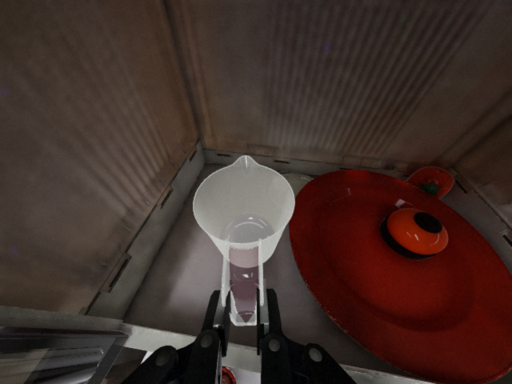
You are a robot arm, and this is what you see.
Operator: camera to the toy tomato seen at (432, 179) distance pls
Measure in m. Roughly is fine.
Robot: around 0.26 metres
Operator: camera to the orange dome seen at (426, 229) distance pls
Measure in m. Roughly is fine.
Robot: around 0.20 metres
Operator: How big is the sideways gap from the hand to the toy tomato seen at (432, 179), and which way? Measure in m. Roughly is fine.
Robot: right: 0.28 metres
Operator: How far do I need to slide sideways to line up with the orange dome seen at (426, 229)? Measure in m. Roughly is fine.
Robot: right: 0.21 metres
Operator: How far should the fingers shift up or down, in the wrist frame, to be in line with the toy tomato seen at (432, 179)? Measure in m. Roughly is fine.
Robot: up: 0.06 metres
